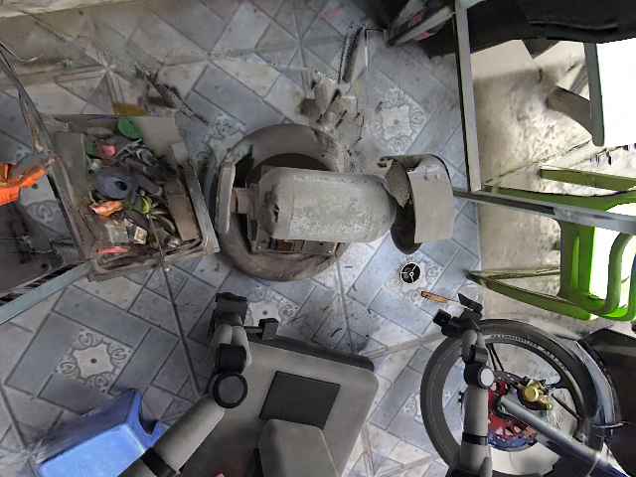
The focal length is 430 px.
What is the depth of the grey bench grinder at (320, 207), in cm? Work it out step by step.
Actual span ≈ 47.4 cm
Edge pixels: (215, 212), (453, 202)
Apparent span = √((453 − 215)² + (212 − 202)²) = 238 px
Depth = focal length × actual span / apparent span = 430 × 47.4 / 238 = 85.6 cm
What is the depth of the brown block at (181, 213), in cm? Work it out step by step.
Actual span ≈ 11.2 cm
Edge pixels: (174, 193), (190, 239)
Apparent span = √((190 − 174)² + (239 − 193)²) = 49 px
Depth = focal length × actual span / apparent span = 430 × 11.2 / 49 = 98.3 cm
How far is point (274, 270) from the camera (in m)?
1.237
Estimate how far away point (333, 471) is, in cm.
106.8
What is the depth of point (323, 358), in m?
1.316
